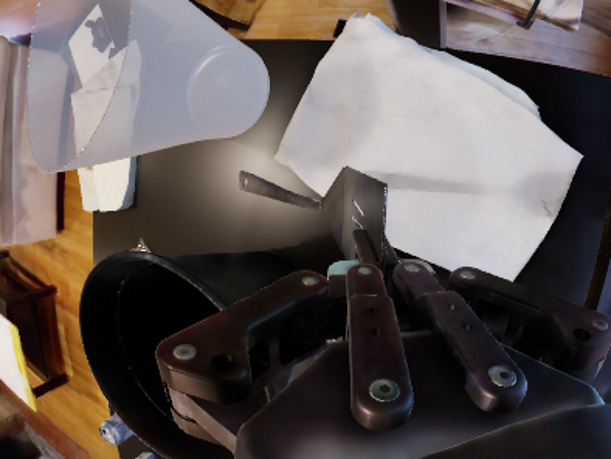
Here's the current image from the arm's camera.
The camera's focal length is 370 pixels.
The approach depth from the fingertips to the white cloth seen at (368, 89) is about 36.2 centimeters.
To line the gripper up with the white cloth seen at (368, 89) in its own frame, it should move 5.8 centimeters to the right and 6.3 centimeters up.
